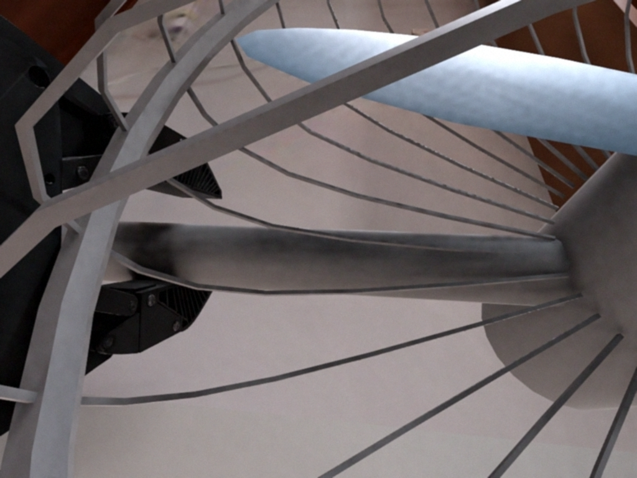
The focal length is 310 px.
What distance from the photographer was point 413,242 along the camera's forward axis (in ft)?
0.455

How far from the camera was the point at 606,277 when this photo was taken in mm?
113

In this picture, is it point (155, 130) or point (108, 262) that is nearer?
point (155, 130)

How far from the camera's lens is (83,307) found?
0.220ft

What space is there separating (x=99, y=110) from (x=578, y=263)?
0.609ft

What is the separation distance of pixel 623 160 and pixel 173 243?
18.0 cm

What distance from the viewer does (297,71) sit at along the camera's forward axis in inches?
3.13

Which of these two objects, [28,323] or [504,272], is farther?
[504,272]

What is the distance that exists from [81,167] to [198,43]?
0.205ft

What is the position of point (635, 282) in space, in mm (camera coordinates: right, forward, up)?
(104, 103, -14)

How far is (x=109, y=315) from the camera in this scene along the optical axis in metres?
0.117

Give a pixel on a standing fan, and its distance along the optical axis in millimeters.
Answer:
(578,302), 127 millimeters

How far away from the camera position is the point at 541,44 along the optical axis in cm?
61.4

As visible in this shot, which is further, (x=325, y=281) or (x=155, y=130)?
(x=325, y=281)

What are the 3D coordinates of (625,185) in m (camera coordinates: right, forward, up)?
(0.102, 0.104, 0.018)

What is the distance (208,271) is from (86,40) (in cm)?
127.1

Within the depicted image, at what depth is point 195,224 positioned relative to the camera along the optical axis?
158 mm

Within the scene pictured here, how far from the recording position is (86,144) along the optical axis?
0.107 metres
